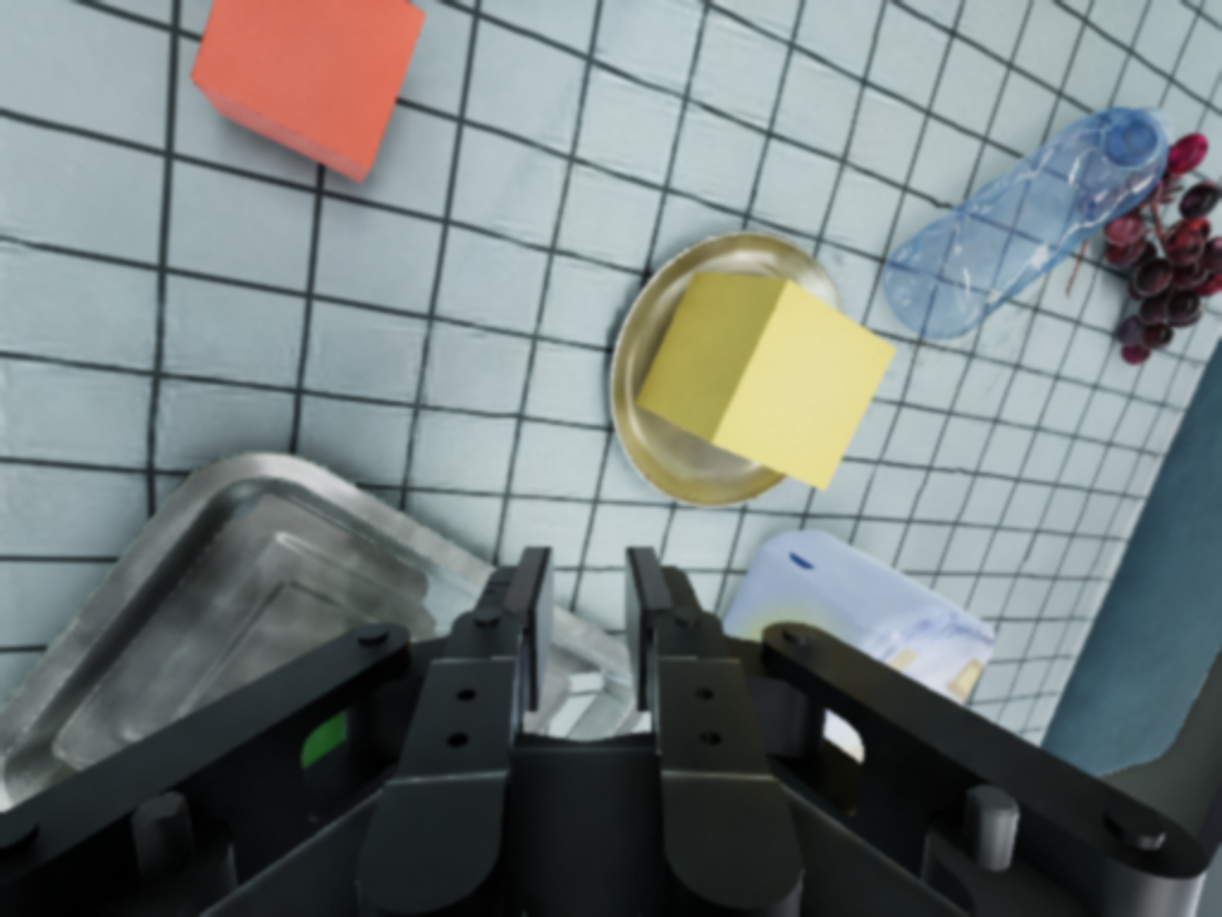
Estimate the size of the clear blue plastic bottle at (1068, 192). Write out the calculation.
Actual size ≈ 18.3 cm
Edges: (895, 316), (1170, 119)
Size in the image = √((1170 - 895)² + (316 - 119)²) = 338 px
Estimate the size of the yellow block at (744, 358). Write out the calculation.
Actual size ≈ 9.6 cm
Edges: (672, 322), (861, 417)
Size in the image = √((861 - 672)² + (417 - 322)²) = 212 px
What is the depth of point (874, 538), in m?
0.414
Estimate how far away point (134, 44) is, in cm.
20.2
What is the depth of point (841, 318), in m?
0.255
